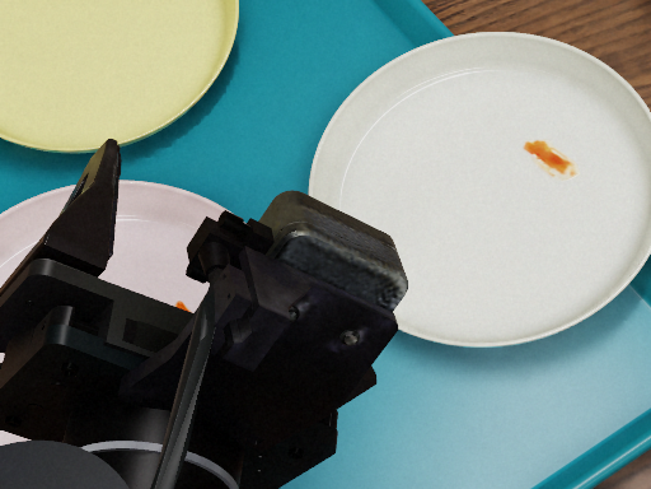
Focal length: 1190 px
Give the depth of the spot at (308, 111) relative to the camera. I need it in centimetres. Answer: ~68.5 centimeters
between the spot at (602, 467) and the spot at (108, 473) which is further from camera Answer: the spot at (602, 467)
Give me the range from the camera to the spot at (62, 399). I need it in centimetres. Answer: ~36.8 centimeters
